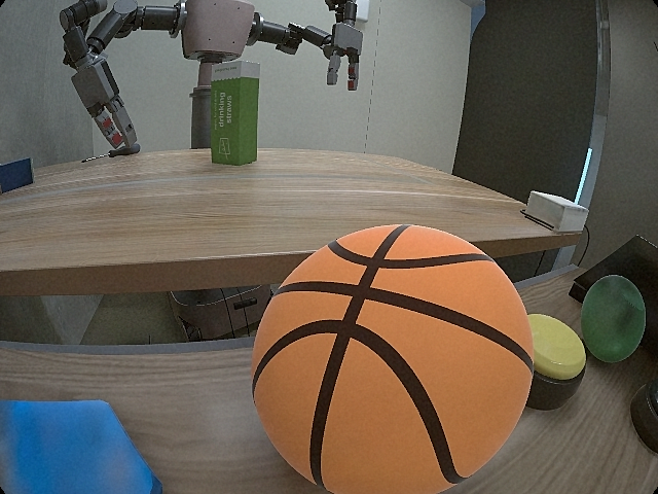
Farther one, the orange basketball at pixel x=410, y=348 or the dark blue box at pixel x=22, y=172?

It would be the dark blue box.

Nearer to camera: the white box at pixel x=563, y=218, or the point at x=580, y=420?

The point at x=580, y=420, by the look of it.

Distance of the orange basketball at pixel x=410, y=348 relative to the dark blue box at pixel x=22, y=172, in mm?

Around 730 millimetres.

distance from the white box at pixel x=563, y=218 to the point at x=488, y=262, in mm?

~393 millimetres

please estimate depth for the point at x=409, y=205
Give it in mm.

About 343 millimetres.

What's the range from the camera to the point at x=488, y=262, in mm?

Estimated at 80 millimetres.

Depth of the point at x=58, y=308 from the viewer, in mm?

About 816 millimetres.

